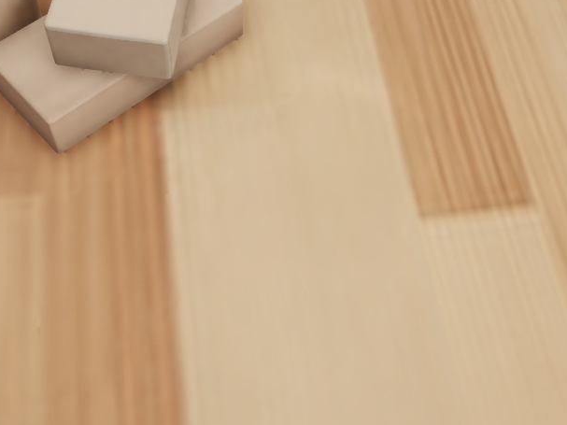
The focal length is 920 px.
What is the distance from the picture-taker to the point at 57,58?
0.726ft

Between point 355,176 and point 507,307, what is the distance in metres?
0.049

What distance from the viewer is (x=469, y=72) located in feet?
0.801

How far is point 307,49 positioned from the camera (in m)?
0.247

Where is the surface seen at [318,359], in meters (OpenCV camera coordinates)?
(0.008, 0.032, 0.204)

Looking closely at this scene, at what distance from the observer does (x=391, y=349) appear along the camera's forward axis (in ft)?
0.673

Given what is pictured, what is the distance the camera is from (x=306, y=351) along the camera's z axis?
20.4 centimetres

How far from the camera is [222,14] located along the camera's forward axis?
0.234 m

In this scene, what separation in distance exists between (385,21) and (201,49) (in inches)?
2.06

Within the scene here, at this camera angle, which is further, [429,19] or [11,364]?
[429,19]

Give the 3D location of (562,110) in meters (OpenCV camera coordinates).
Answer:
(0.074, -0.027, 0.239)

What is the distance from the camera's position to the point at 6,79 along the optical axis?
0.729 ft

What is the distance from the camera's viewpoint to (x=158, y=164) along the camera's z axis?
0.745ft

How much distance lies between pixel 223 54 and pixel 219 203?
4.5cm

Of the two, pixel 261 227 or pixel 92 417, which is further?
pixel 261 227

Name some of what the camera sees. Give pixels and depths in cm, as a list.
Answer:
- natural wood rectangular block (65, 103): 21.9 cm

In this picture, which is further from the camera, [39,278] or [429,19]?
[429,19]

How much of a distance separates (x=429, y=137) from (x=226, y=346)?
0.075 metres
